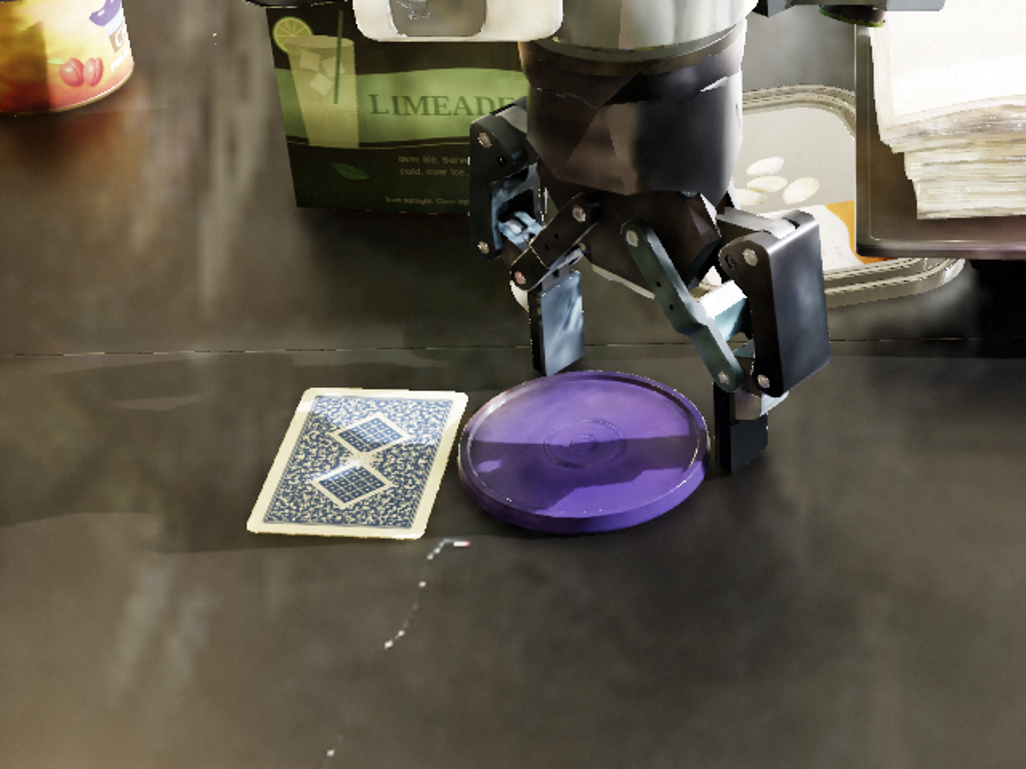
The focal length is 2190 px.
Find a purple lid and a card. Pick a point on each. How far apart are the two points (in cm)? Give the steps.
Purple lid: at (632, 467), depth ≈ 77.7 cm
Card: at (371, 467), depth ≈ 79.2 cm
Gap in the image plane ≈ 9.4 cm
Depth gap = 79.2 - 77.7 = 1.5 cm
Straight-line distance = √(gap in the image plane² + depth gap²) = √(9.4² + 1.5²) = 9.5 cm
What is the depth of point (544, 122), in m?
0.717
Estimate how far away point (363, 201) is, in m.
0.946
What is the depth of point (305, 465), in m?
0.795
